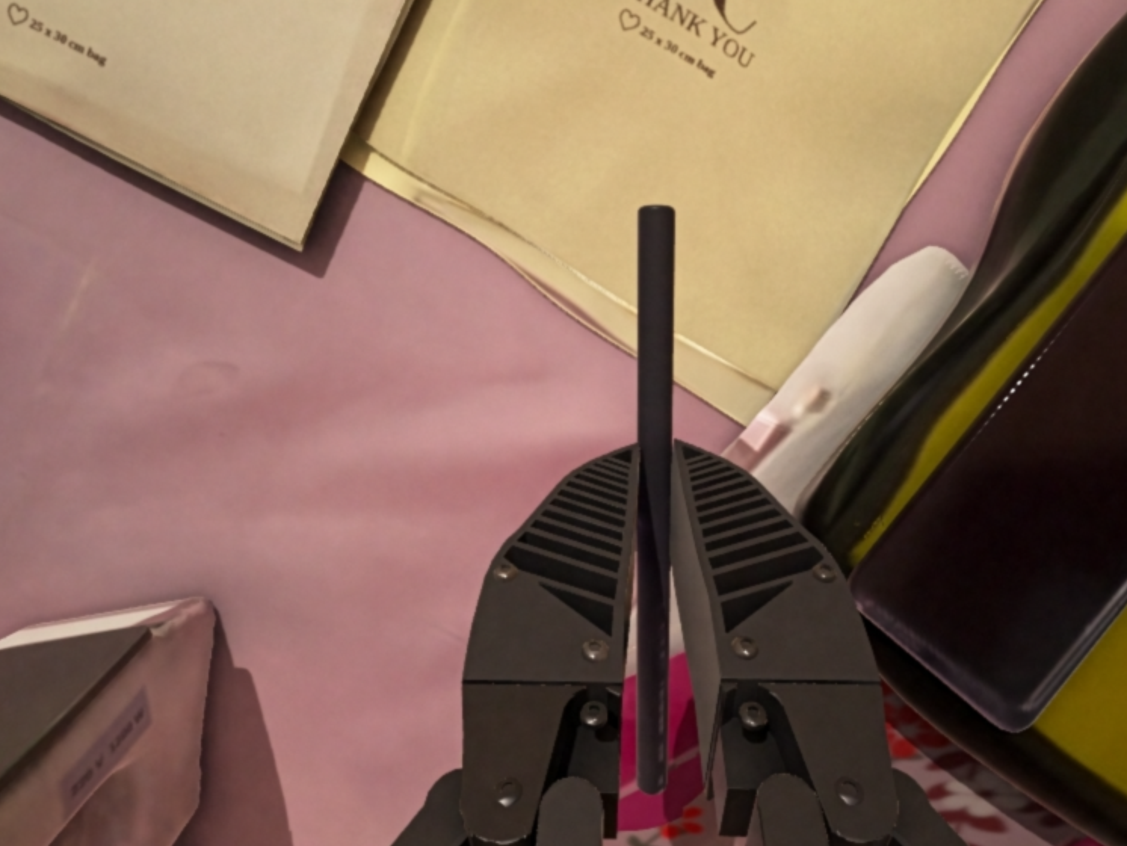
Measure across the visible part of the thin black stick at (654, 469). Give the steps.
Actual span ≈ 13.9 cm
Edge pixels: (653, 794), (656, 203)
Span in pixels = √((656 − 653)² + (794 − 203)²) = 591 px
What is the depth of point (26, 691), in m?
0.232
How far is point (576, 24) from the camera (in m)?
0.274
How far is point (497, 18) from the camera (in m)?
0.273
